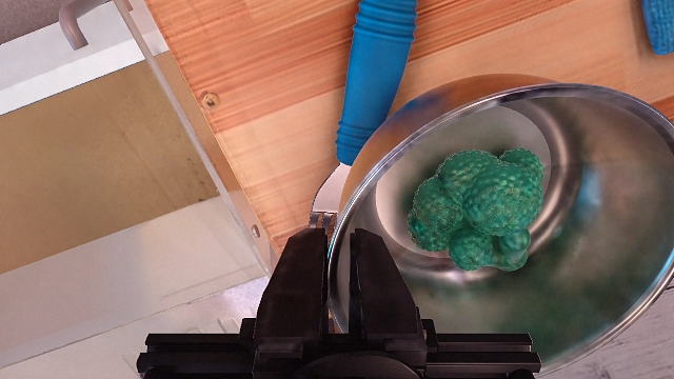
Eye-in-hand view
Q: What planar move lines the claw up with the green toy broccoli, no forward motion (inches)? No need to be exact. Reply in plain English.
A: Needs 2 inches to the right and 1 inch up to point at the green toy broccoli.
